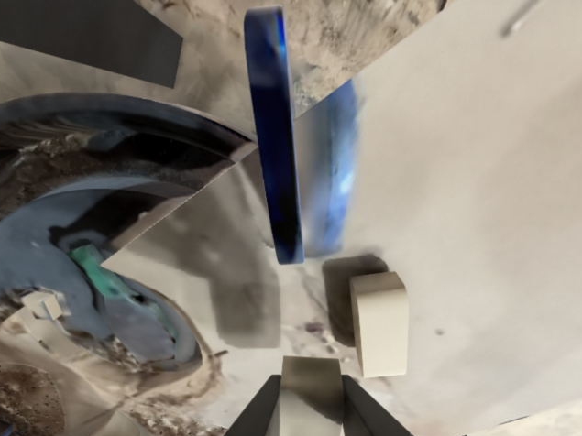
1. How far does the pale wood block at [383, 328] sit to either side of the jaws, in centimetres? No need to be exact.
Estimate: 4 cm to the right.
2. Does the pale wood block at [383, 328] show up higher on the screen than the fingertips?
Yes.
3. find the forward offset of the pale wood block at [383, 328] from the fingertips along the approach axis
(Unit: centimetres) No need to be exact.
I'd say 2 cm.
